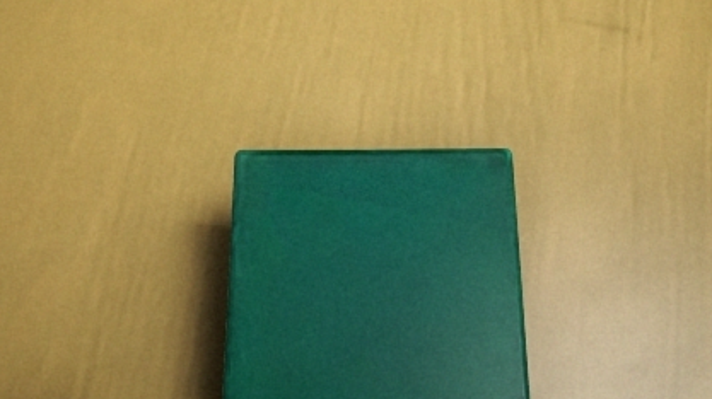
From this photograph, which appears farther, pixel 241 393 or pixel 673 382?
pixel 673 382

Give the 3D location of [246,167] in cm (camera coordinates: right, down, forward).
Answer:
(-2.0, -0.6, 12.5)

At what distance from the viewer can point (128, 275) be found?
0.170 m

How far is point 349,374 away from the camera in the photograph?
0.115 metres

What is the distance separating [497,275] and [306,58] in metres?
0.092

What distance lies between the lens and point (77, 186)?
0.177 metres

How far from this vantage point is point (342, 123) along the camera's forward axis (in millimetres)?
182

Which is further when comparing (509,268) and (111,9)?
(111,9)

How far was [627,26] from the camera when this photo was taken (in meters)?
0.190

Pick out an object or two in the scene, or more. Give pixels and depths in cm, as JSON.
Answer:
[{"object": "green block", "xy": [350, 318], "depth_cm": 11.8}]

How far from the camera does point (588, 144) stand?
18.1cm

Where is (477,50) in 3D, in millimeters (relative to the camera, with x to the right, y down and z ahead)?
(33, -40, 188)

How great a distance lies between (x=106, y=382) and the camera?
163 millimetres

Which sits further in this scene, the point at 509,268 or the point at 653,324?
the point at 653,324

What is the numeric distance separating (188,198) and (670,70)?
0.429 feet

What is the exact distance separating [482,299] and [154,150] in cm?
9.9

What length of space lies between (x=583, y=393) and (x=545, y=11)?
0.100 m

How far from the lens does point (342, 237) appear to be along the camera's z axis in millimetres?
122
